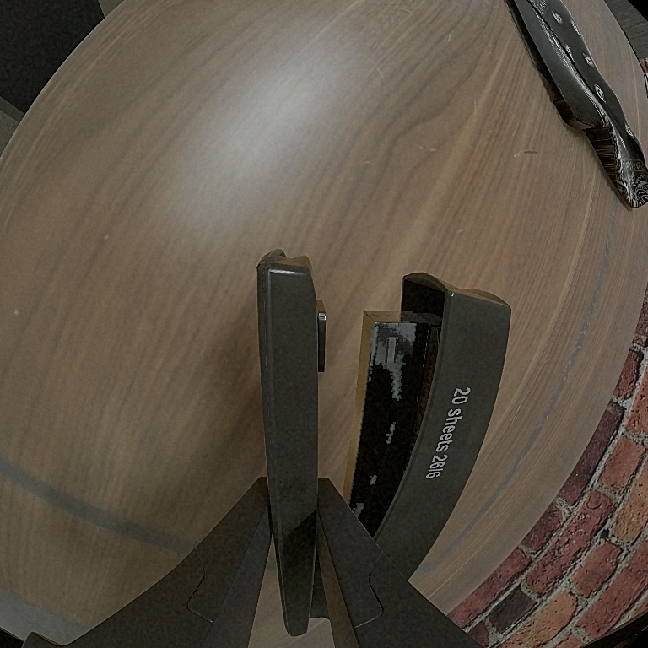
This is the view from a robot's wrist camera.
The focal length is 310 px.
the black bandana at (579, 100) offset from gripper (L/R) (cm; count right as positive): 26.4
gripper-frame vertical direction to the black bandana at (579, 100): up
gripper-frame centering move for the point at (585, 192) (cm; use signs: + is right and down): (29.1, -12.1)
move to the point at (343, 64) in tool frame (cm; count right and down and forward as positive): (2.3, -15.8, 11.2)
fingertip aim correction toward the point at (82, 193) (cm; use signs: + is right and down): (-10.1, -9.1)
